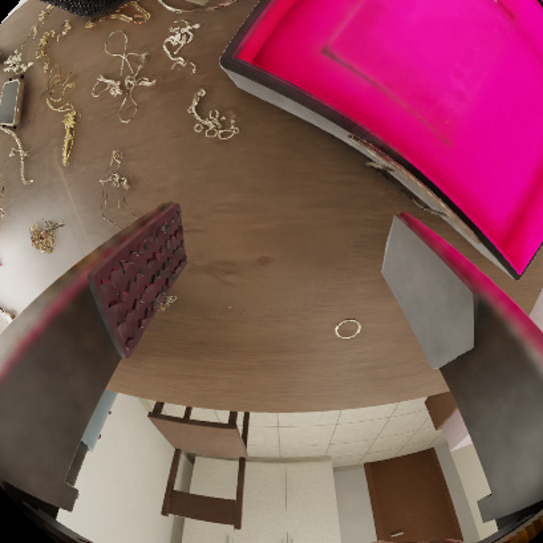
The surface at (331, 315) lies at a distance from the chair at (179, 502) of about 52 inches.
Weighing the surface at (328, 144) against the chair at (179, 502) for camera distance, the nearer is the surface at (328, 144).
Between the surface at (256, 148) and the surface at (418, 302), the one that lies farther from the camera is the surface at (256, 148).
